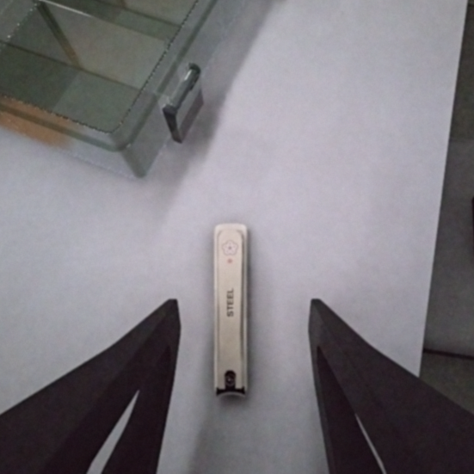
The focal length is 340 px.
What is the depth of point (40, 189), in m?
0.163
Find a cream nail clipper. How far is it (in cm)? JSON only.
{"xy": [230, 287], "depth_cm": 13.7}
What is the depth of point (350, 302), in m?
0.148
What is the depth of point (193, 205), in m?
0.161
